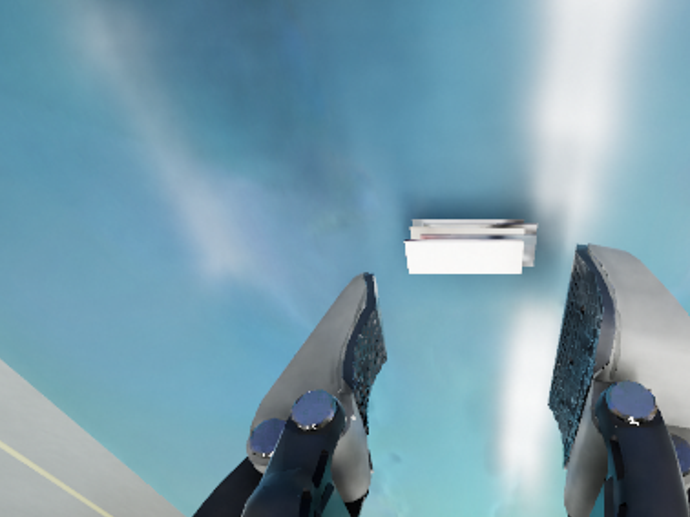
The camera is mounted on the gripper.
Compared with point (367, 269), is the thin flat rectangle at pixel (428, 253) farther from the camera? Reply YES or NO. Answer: NO
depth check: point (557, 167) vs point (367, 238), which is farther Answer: point (367, 238)
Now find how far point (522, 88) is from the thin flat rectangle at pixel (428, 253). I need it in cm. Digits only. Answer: 5.0
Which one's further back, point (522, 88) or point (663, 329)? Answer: point (522, 88)
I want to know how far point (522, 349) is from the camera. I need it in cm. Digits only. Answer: 17.4
